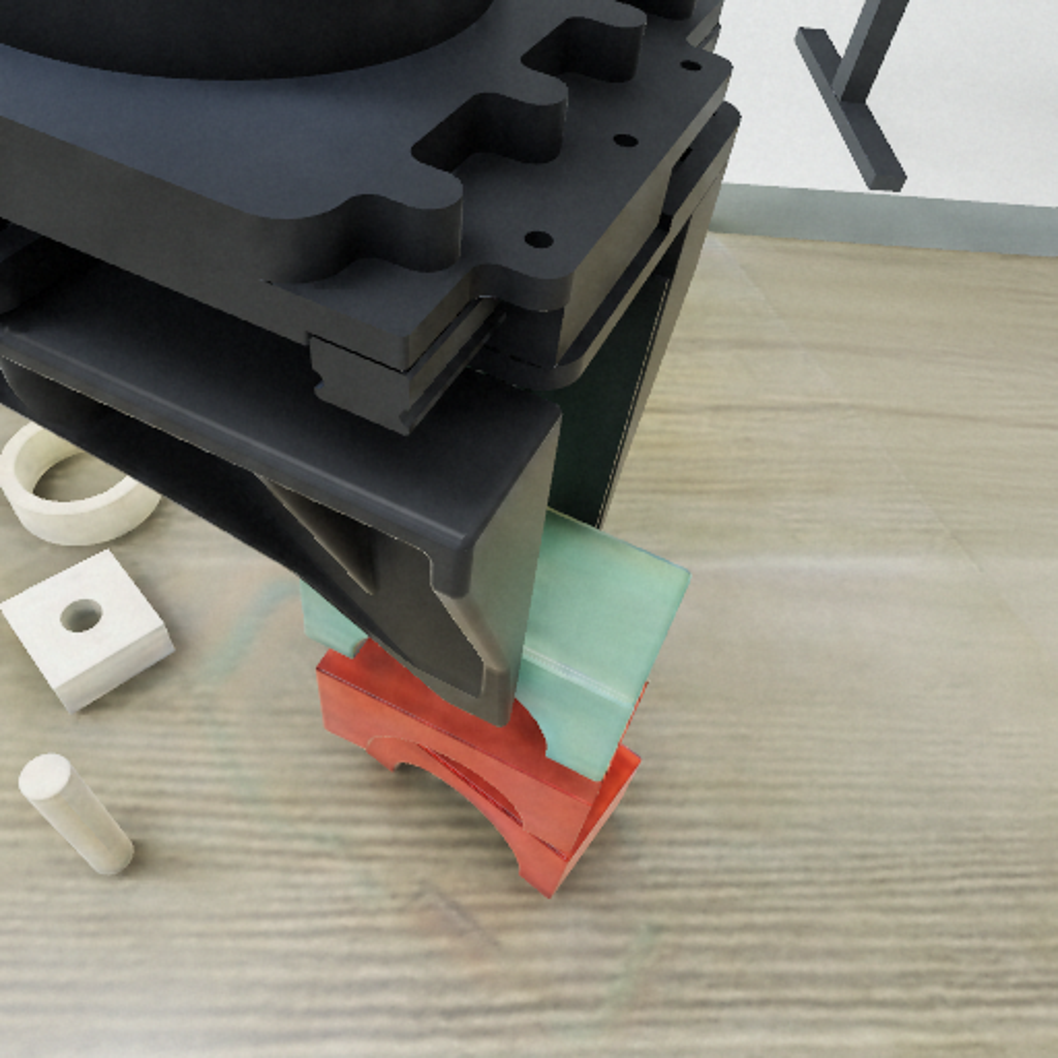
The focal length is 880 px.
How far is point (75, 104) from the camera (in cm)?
6.8
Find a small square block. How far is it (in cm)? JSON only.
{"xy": [65, 639], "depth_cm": 21.4}
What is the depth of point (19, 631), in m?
0.21
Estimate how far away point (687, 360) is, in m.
0.33
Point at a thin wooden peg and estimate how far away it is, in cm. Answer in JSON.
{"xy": [96, 823], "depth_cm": 17.7}
